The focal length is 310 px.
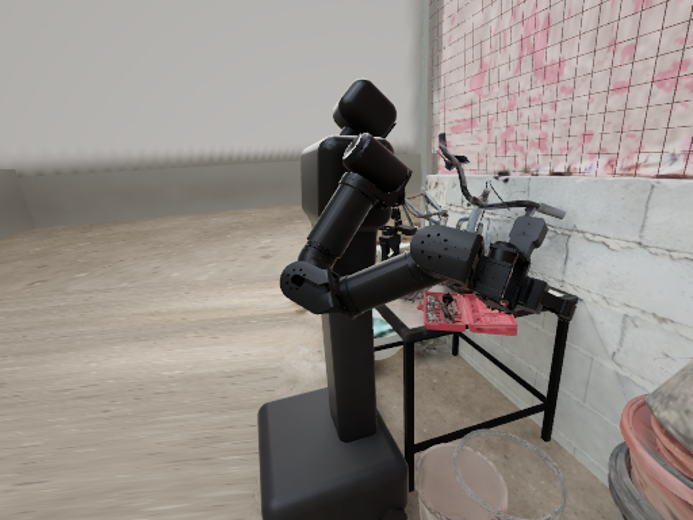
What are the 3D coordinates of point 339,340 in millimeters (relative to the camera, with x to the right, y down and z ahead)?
(-22, 242, 943)

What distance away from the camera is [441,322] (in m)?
0.950

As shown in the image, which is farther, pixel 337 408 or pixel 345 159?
pixel 337 408

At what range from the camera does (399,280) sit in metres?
0.539

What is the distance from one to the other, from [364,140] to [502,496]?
969 mm

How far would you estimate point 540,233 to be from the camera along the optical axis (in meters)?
0.534

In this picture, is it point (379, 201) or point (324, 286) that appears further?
point (379, 201)

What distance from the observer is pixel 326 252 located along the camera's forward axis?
2.105 feet

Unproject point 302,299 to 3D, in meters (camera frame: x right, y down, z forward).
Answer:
(-0.079, 0.072, 0.565)

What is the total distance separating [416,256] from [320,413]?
92.8 cm

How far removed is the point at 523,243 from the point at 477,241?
0.135m

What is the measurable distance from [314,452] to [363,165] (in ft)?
2.998

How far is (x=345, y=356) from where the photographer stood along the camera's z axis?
3.159ft

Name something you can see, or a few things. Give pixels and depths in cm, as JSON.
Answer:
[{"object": "red tool case", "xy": [471, 314], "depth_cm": 98.5}]

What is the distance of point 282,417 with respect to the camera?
1178mm

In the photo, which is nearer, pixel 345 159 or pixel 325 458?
pixel 345 159

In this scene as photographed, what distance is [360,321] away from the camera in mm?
946

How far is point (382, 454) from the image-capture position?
1.004 m
